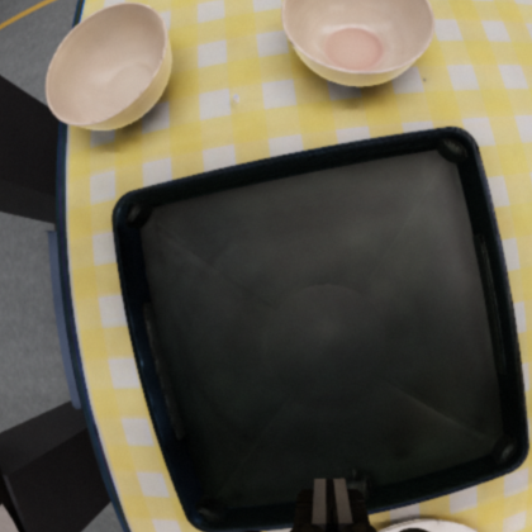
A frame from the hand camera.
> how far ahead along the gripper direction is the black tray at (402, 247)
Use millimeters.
137mm
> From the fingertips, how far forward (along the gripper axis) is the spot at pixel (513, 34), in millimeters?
139mm
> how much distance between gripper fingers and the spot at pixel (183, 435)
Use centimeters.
17.5cm
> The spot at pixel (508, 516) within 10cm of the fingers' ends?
no
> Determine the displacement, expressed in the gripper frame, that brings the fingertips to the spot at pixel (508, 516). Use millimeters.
181mm right, 142mm down, 141mm forward
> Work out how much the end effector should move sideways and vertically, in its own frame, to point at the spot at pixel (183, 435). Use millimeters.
114mm left, 31mm down
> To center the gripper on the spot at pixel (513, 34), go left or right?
right
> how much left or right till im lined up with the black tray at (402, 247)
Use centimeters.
6.0cm right
